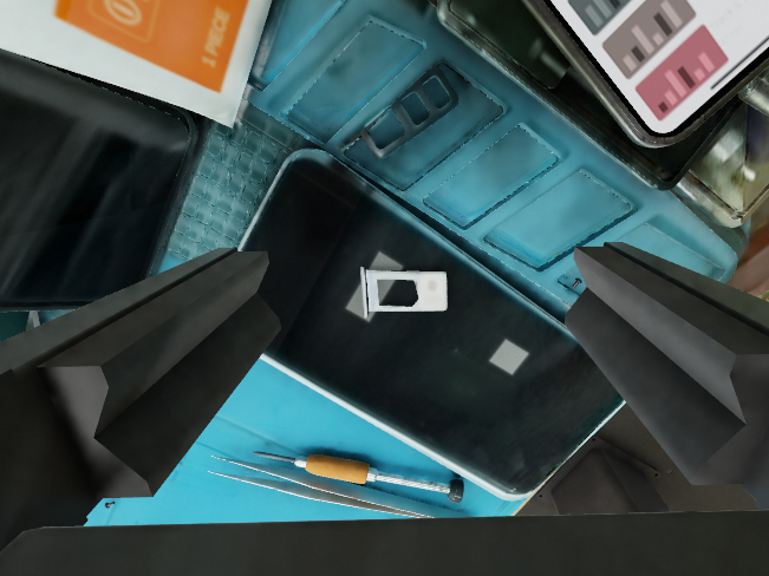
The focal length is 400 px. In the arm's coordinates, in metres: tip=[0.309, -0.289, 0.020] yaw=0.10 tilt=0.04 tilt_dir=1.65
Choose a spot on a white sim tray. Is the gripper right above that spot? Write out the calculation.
White sim tray: pixel (435, 279)
Where the gripper would land: (422, 251)
Offset right in the picture: about 0.005 m
Offset up in the picture: about -0.011 m
Picture right, in the arm's axes = (cos(yaw), sin(yaw)) = (cos(0.10), sin(0.10)) = (0.995, 0.100)
Picture up, in the arm's axes = (-sin(yaw), cos(yaw)) = (-0.100, 0.995)
Move = offset right * picture right + offset up * picture up = 0.005 * (0.995, 0.100) + (-0.011) * (-0.100, 0.995) = (0.006, -0.010) m
Goal = tip + move = (0.309, -0.289) + (0.006, -0.010) = (0.315, -0.299) m
Distance to move = sqrt(0.006^2 + (-0.010)^2) = 0.012 m
Lined up (within 0.02 m)? 0.012 < 0.02, so yes
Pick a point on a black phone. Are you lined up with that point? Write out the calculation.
Black phone: pixel (467, 413)
Where the gripper would land: (422, 251)
Offset right in the picture: about 0.018 m
Offset up in the picture: about -0.069 m
Picture right, in the arm's axes = (cos(yaw), sin(yaw)) = (cos(0.10), sin(0.10)) = (0.995, 0.100)
Picture up, in the arm's axes = (-sin(yaw), cos(yaw)) = (-0.100, 0.995)
Move = offset right * picture right + offset up * picture up = 0.018 * (0.995, 0.100) + (-0.069) * (-0.100, 0.995) = (0.025, -0.067) m
Goal = tip + move = (0.309, -0.289) + (0.025, -0.067) = (0.334, -0.356) m
Distance to move = sqrt(0.025^2 + (-0.067)^2) = 0.072 m
Lined up (within 0.02 m)? 0.072 >= 0.02, so no
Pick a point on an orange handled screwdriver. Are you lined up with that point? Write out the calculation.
Orange handled screwdriver: pixel (362, 469)
Where the gripper would land: (422, 251)
Offset right in the picture: about -0.029 m
Offset up in the picture: about -0.102 m
Picture right, in the arm's axes = (cos(yaw), sin(yaw)) = (cos(0.10), sin(0.10)) = (0.995, 0.100)
Picture up, in the arm's axes = (-sin(yaw), cos(yaw)) = (-0.100, 0.995)
Move = offset right * picture right + offset up * picture up = -0.029 * (0.995, 0.100) + (-0.102) * (-0.100, 0.995) = (-0.019, -0.104) m
Goal = tip + move = (0.309, -0.289) + (-0.019, -0.104) = (0.290, -0.393) m
Distance to move = sqrt((-0.019)^2 + (-0.104)^2) = 0.106 m
Lined up (within 0.02 m)? 0.106 >= 0.02, so no
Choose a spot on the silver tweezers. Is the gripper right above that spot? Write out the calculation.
Silver tweezers: pixel (336, 491)
Where the gripper would land: (422, 251)
Offset right in the picture: about -0.043 m
Offset up in the picture: about -0.113 m
Picture right, in the arm's axes = (cos(yaw), sin(yaw)) = (cos(0.10), sin(0.10)) = (0.995, 0.100)
Picture up, in the arm's axes = (-sin(yaw), cos(yaw)) = (-0.100, 0.995)
Move = offset right * picture right + offset up * picture up = -0.043 * (0.995, 0.100) + (-0.113) * (-0.100, 0.995) = (-0.031, -0.117) m
Goal = tip + move = (0.309, -0.289) + (-0.031, -0.117) = (0.278, -0.406) m
Distance to move = sqrt((-0.031)^2 + (-0.117)^2) = 0.121 m
Lined up (within 0.02 m)? 0.121 >= 0.02, so no
